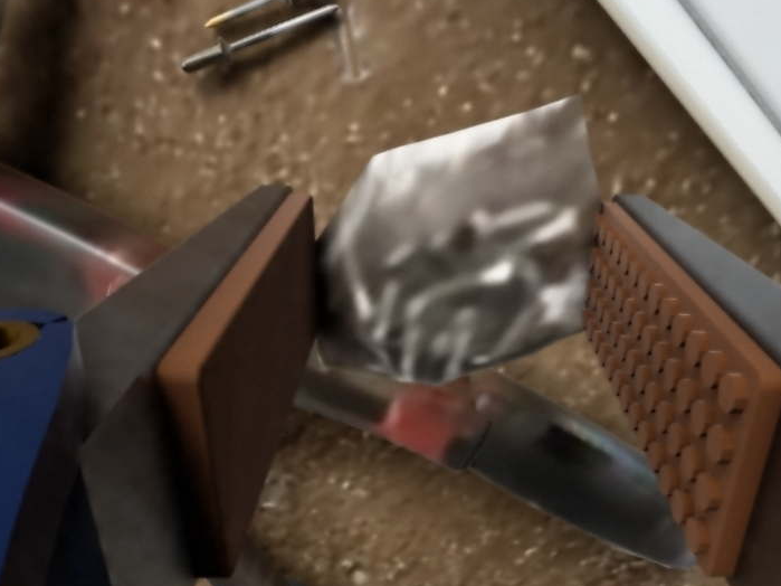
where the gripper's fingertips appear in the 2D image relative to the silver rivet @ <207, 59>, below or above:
below
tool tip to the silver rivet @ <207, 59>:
10 cm
